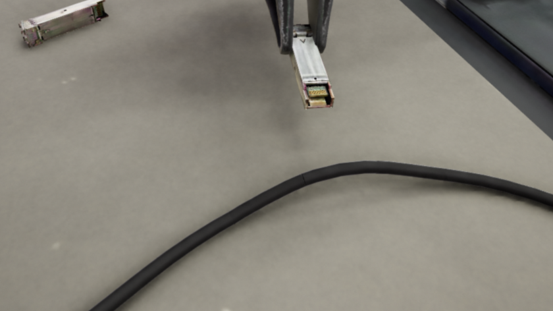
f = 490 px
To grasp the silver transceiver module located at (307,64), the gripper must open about 0.015 meters.
